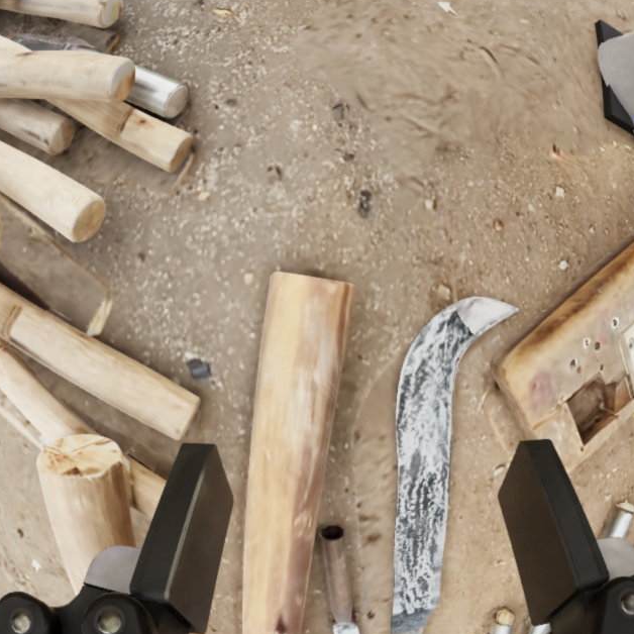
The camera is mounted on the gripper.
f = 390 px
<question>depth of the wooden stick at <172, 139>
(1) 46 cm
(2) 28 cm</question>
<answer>2</answer>
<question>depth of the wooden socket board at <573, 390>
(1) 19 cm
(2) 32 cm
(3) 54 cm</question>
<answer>2</answer>
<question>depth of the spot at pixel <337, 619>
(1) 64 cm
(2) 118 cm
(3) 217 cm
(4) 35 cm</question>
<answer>4</answer>
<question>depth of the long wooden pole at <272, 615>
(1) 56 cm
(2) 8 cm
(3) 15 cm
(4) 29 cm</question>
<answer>4</answer>
